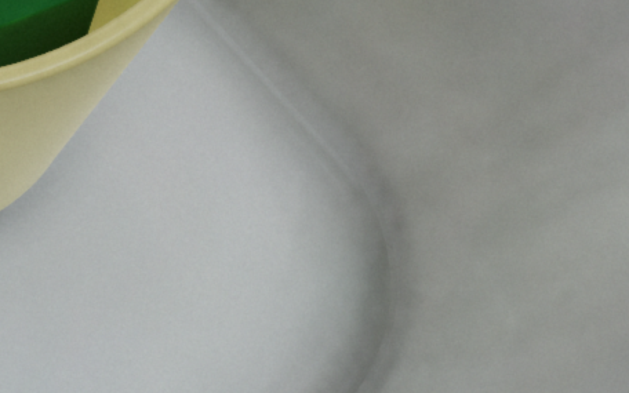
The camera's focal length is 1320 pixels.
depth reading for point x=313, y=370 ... 212 millimetres
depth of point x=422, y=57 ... 197 millimetres
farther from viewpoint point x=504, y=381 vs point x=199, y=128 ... Point x=199, y=128
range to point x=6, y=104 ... 128 millimetres
